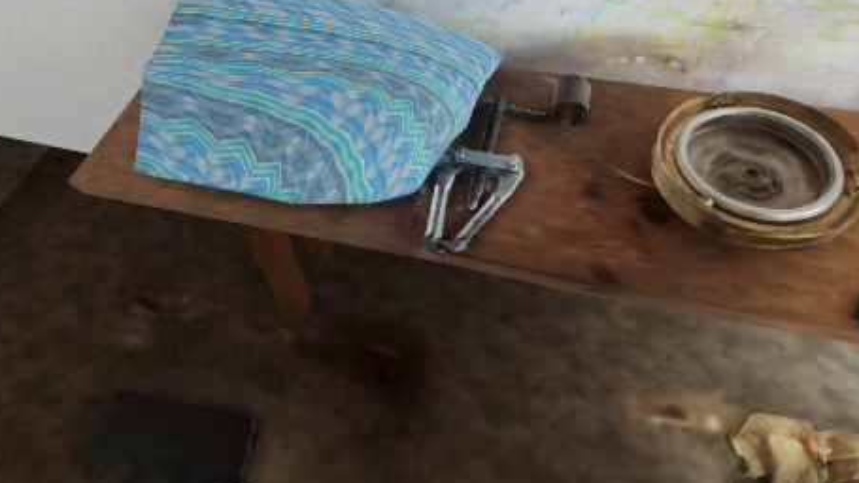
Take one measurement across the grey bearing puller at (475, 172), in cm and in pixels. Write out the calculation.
Real size ≈ 9.3 cm
Edges: (449, 154), (508, 196)
Size in pixels = √((508 - 449)² + (196 - 154)²) = 72 px
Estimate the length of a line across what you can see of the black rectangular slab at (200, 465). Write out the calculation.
Real size ≈ 20.2 cm
Edges: (139, 452), (241, 475)
Size in pixels = √((241 - 139)² + (475 - 452)²) = 105 px
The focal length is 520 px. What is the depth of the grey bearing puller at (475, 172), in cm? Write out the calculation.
Distance from the camera = focal length · real size / size in pixels = 520 · 9.3 / 72 = 67.2 cm
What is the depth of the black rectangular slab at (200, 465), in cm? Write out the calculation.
Distance from the camera = focal length · real size / size in pixels = 520 · 20.2 / 105 = 100.0 cm
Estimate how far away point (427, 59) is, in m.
0.620
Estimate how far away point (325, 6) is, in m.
0.759
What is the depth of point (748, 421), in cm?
92.9
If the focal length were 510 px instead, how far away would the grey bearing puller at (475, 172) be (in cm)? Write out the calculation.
Distance from the camera = focal length · real size / size in pixels = 510 · 9.3 / 72 = 65.9 cm
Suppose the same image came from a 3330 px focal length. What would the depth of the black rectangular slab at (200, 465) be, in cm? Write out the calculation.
Distance from the camera = focal length · real size / size in pixels = 3330 · 20.2 / 105 = 640.6 cm
